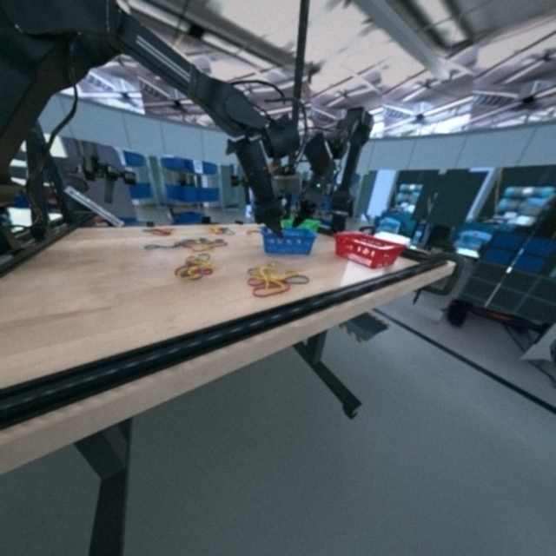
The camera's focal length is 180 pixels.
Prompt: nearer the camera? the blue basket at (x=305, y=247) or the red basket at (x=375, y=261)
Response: Pretty sure it's the red basket.

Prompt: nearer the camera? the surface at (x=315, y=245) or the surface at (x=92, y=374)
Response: Pretty sure it's the surface at (x=92, y=374).

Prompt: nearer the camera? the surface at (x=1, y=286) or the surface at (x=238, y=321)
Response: Pretty sure it's the surface at (x=238, y=321).

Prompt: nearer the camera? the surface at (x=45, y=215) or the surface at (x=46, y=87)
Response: Pretty sure it's the surface at (x=46, y=87).

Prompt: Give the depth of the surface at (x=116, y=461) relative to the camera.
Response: Around 60.9 cm.

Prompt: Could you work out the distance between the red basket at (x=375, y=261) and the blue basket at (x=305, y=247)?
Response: It comes to 17.6 cm.

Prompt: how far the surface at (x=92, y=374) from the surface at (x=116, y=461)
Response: Around 81.9 cm.

